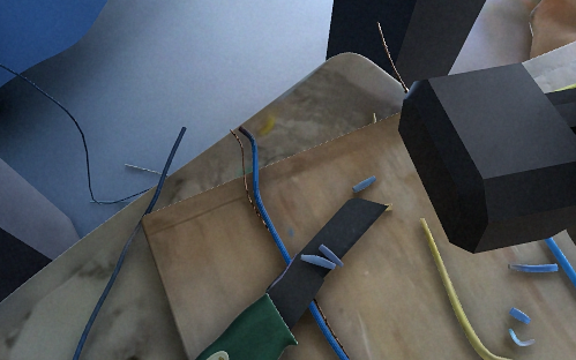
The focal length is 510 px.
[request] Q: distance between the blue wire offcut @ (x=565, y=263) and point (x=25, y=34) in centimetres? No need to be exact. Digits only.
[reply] 68
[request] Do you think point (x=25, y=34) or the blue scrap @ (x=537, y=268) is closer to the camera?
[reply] blue scrap @ (x=537, y=268)
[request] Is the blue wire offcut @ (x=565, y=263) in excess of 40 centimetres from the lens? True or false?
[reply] false
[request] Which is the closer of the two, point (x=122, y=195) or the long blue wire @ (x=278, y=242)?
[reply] long blue wire @ (x=278, y=242)
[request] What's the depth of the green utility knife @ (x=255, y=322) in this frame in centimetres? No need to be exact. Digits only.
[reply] 25
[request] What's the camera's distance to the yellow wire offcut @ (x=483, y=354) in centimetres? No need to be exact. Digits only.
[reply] 26
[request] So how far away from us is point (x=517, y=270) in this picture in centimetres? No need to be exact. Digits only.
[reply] 29
